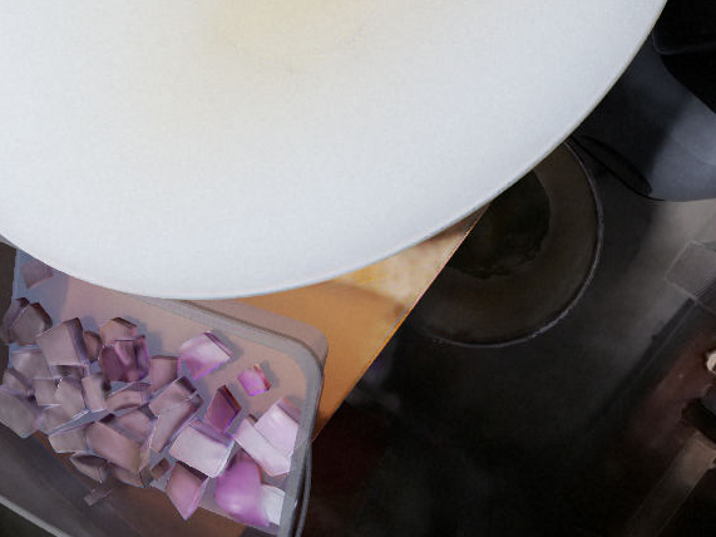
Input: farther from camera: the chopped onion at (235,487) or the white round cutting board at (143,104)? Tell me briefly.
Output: The chopped onion is further away.
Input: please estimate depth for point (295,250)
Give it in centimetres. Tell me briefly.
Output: Around 22.4 centimetres.
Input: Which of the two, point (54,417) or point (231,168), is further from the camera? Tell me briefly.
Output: Point (54,417) sits farther back.
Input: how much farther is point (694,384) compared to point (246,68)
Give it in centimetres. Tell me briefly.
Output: The gap is 52.3 centimetres.
